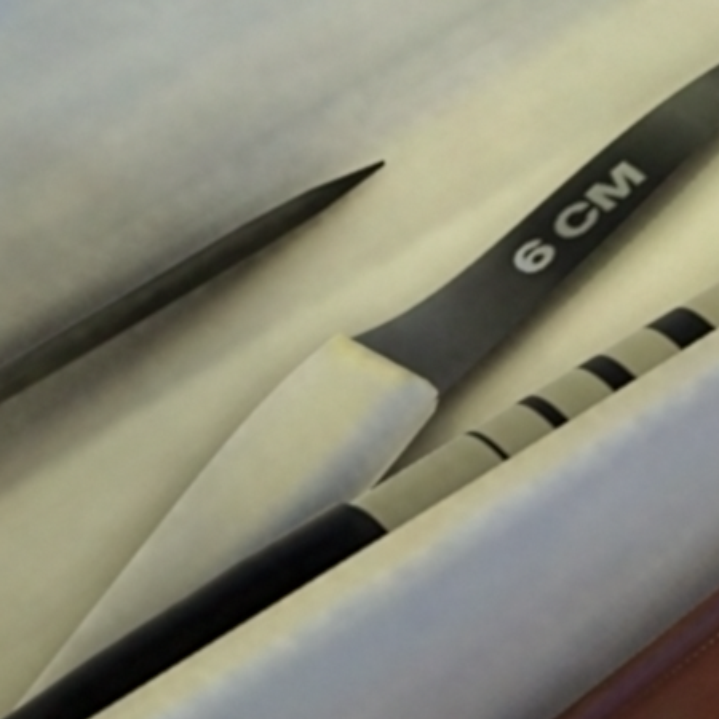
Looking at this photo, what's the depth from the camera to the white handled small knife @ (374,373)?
Roughly 62.1 centimeters from the viewpoint.
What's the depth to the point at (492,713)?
Somewhere near 56.9 centimeters.
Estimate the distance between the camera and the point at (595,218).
The point at (595,218) sits about 63.3 centimeters away.
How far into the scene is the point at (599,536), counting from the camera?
The depth is 56.5 centimeters.
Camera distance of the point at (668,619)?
Close to 57.5 centimeters.
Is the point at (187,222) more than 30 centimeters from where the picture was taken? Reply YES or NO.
YES
